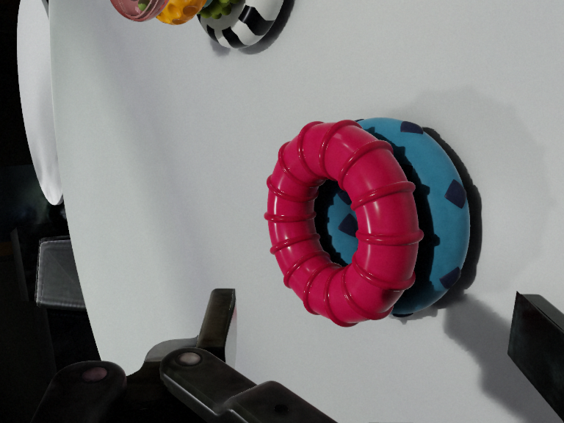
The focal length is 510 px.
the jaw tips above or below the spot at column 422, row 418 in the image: above
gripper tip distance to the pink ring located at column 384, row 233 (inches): 1.5
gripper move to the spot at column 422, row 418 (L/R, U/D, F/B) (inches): right 1.9; down 4.0; forward 2.9
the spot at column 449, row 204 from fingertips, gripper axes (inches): right 1.7; up 0.8; forward 1.9
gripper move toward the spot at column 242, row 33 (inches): left 1.9; up 3.8; forward 7.2
